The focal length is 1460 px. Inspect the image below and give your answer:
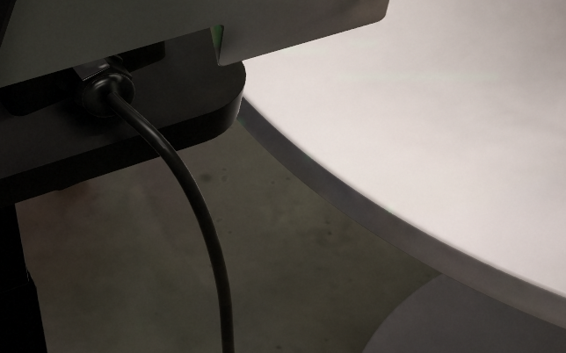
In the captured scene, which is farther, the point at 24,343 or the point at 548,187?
the point at 24,343

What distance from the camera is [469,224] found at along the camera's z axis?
765mm

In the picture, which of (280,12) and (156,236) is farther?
(156,236)

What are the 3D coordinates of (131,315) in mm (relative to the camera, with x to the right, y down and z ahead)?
(-170, 156, 1631)

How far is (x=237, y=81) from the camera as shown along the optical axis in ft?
2.078

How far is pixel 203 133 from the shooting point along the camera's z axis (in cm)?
62.8

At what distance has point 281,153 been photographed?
0.826 m

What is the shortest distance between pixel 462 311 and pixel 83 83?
1.089 m

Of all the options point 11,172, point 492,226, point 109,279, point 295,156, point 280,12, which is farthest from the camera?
point 109,279

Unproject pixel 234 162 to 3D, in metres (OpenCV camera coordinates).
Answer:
(-0.061, -0.017, 1.808)

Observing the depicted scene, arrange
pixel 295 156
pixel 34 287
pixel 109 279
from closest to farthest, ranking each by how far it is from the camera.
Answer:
pixel 295 156 < pixel 34 287 < pixel 109 279

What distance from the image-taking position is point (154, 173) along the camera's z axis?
1.793 meters

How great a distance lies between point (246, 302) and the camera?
1.646m

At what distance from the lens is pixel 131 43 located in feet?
1.053

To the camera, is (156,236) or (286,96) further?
(156,236)

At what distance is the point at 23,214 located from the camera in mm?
1741

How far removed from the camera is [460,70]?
853 mm

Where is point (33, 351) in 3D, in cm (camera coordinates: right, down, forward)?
(-19.1, 13.4, 111.6)

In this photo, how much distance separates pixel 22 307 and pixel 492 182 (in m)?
0.432

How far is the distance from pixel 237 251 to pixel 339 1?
137.0cm

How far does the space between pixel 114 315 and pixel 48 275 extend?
0.329 ft

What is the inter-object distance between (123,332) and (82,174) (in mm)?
1021

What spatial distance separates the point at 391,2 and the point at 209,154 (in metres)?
0.937
